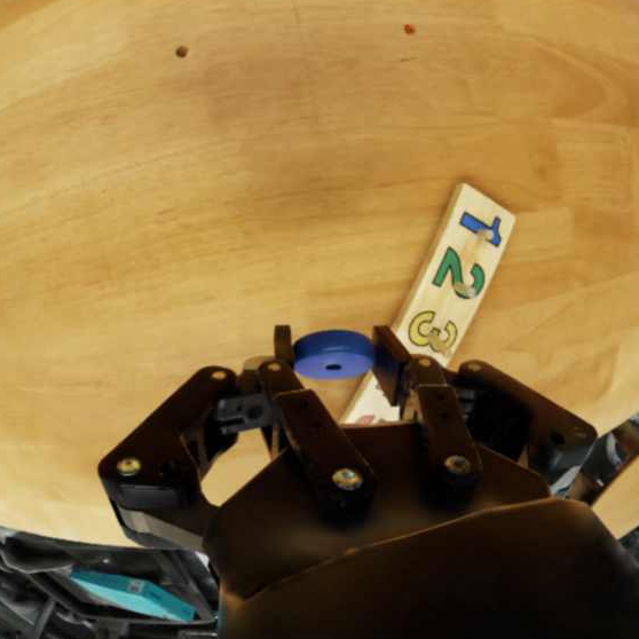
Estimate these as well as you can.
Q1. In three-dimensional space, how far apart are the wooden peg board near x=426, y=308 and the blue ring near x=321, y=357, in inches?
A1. 4.9 in.

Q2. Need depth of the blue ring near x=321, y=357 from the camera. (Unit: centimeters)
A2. 14.8 cm.

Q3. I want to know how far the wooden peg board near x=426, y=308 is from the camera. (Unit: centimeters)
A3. 24.6 cm.

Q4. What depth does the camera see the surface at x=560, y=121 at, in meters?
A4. 0.225 m.

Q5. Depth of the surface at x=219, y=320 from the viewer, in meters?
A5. 0.240 m.

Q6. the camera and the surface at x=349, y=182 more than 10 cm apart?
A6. Yes.

